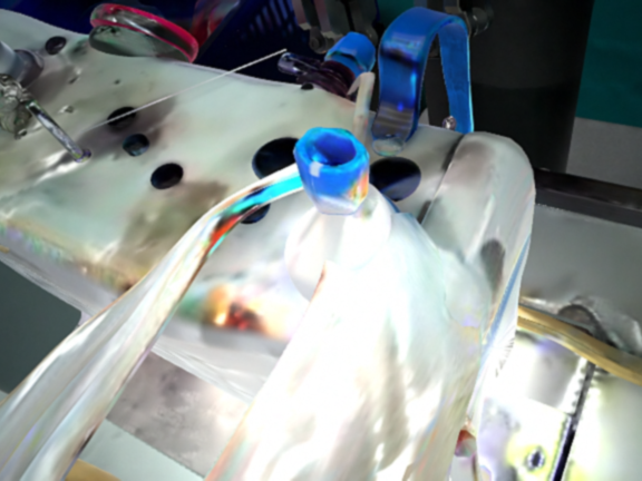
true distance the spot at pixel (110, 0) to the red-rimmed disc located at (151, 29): 99.4 centimeters
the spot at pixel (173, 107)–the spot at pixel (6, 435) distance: 11.4 centimeters
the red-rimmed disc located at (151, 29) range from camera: 21.8 centimeters
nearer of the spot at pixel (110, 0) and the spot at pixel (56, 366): the spot at pixel (56, 366)
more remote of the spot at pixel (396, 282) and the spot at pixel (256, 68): the spot at pixel (256, 68)
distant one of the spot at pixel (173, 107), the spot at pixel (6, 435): the spot at pixel (173, 107)
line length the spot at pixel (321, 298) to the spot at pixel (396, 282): 1.8 centimeters
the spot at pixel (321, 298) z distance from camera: 13.2 centimeters
